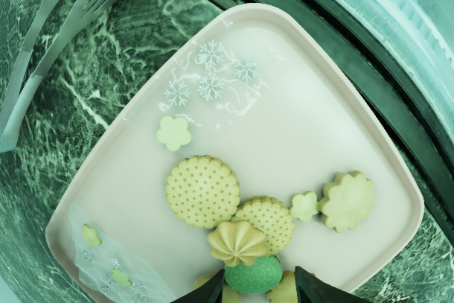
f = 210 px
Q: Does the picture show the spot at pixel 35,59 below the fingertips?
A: No.
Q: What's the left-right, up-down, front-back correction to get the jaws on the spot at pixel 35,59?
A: Approximately 22 cm left, 17 cm up and 1 cm forward.
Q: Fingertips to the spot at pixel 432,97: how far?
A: I estimate 19 cm.
